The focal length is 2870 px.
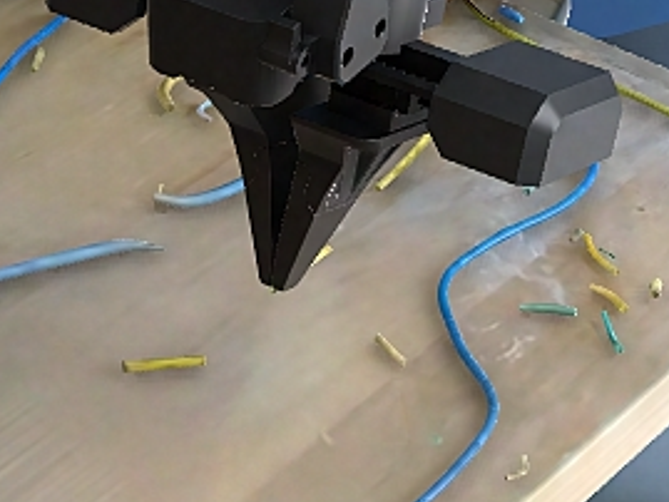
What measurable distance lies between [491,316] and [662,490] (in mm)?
683

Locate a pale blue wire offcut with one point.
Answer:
[110,244]

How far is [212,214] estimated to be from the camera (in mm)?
1065

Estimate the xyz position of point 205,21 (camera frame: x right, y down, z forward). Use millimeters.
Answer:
(-38, -68, 844)

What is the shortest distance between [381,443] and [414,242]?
0.117m

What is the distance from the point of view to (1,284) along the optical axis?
1.024 m

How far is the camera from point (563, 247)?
1060mm

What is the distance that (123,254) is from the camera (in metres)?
1.042

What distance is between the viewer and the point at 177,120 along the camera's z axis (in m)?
1.116

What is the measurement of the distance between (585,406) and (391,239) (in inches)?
4.47

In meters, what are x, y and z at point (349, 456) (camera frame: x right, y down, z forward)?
(0.005, 0.068, 0.957)

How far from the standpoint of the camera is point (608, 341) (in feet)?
3.329

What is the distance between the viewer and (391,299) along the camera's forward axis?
102.8 cm

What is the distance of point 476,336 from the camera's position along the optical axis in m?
1.013
